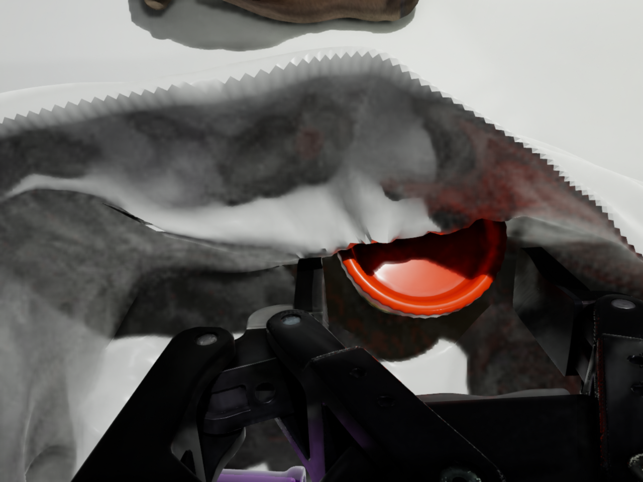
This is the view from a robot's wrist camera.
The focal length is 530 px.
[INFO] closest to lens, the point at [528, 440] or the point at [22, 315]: point at [528, 440]
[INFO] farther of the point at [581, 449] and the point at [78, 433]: point at [78, 433]
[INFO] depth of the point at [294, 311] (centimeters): 12
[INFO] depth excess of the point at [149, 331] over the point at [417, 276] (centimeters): 4
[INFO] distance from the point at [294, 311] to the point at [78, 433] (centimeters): 11
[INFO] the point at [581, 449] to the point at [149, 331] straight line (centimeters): 16
